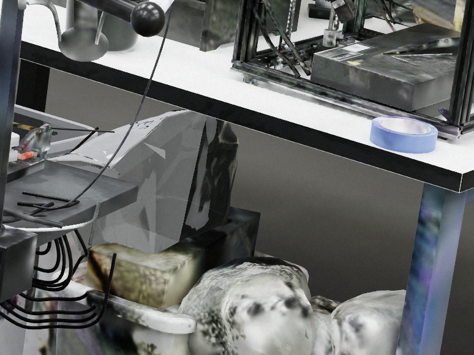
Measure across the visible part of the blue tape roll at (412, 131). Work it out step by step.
Actual size ~ 10.0 cm
Edge pixels: (370, 130), (436, 139)
Size in pixels = sqrt((436 - 370)**2 + (139 - 130)**2) = 67 px
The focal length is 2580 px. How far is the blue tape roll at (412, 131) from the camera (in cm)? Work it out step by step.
Distance = focal length * actual size / size in pixels = 2580 * 10.0 / 67 = 385.1 cm
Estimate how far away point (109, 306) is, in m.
4.09
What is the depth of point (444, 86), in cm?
404.7
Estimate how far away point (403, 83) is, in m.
3.96
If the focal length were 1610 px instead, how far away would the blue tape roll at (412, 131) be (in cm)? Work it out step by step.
Distance = focal length * actual size / size in pixels = 1610 * 10.0 / 67 = 240.3 cm
